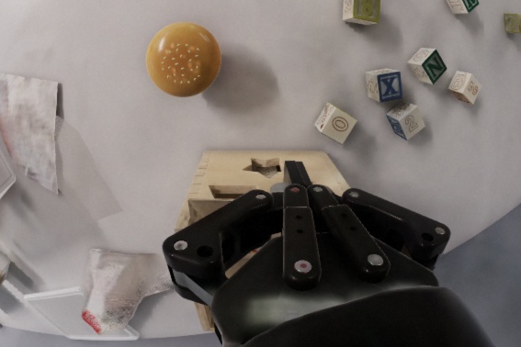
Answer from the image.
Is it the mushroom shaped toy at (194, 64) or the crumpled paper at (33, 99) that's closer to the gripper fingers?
mushroom shaped toy
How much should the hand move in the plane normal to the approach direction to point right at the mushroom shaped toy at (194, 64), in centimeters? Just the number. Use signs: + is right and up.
[-7.6, +7.3]
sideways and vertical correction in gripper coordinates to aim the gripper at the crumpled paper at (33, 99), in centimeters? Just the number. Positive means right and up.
[-32.5, +5.7]
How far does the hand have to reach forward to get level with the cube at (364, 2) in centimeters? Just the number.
8.6
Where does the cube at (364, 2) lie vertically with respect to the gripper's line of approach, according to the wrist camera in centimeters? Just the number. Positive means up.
+13.9
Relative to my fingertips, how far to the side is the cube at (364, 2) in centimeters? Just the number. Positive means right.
+8.2
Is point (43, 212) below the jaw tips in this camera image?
yes
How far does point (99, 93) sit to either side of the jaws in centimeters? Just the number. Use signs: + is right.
-20.7
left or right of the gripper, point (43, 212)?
left
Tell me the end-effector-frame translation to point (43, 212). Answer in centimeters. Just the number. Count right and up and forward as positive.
[-38.4, -13.0, +11.7]
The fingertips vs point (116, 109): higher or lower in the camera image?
lower
